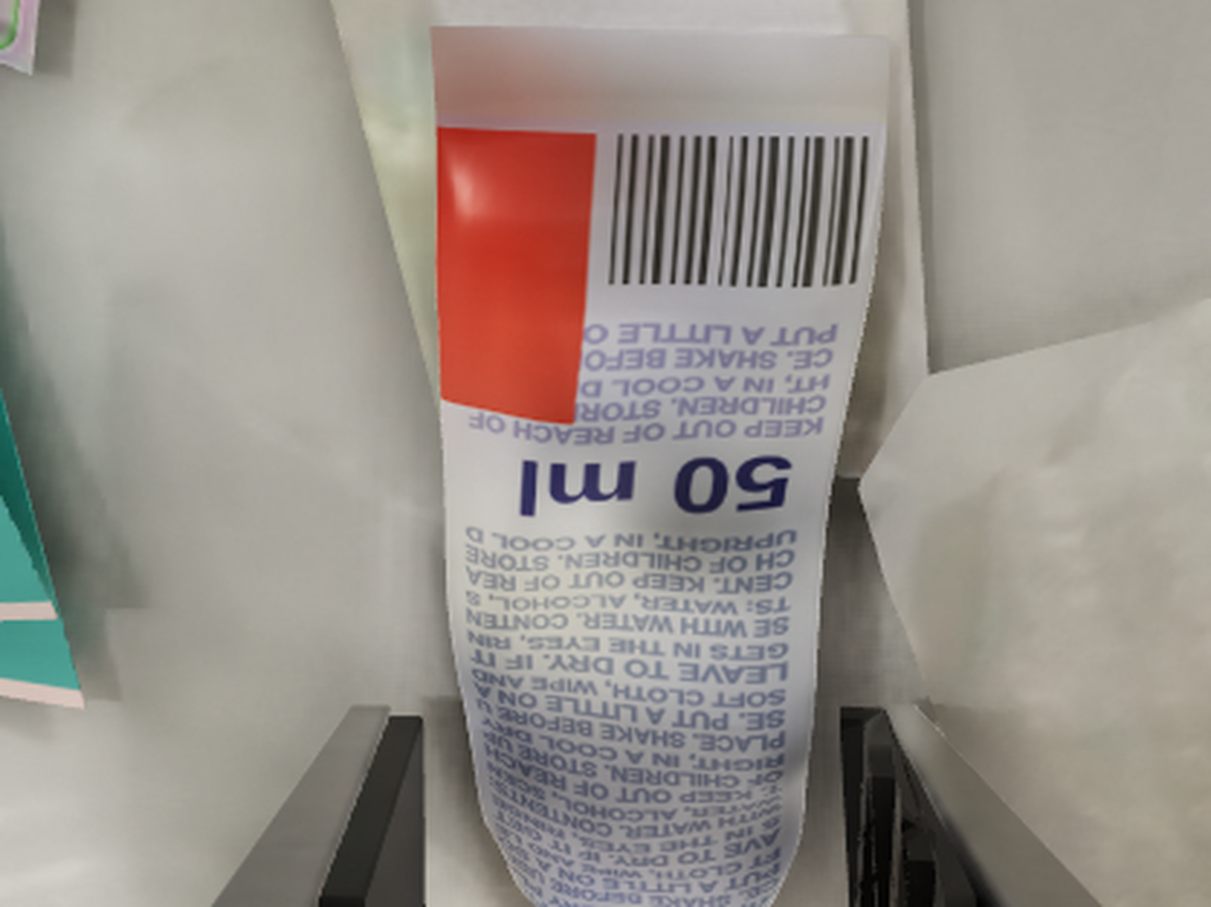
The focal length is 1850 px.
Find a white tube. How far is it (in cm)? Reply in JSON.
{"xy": [688, 241], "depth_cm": 14.4}
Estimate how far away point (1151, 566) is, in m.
0.165
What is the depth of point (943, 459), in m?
0.156
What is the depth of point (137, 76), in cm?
14.7
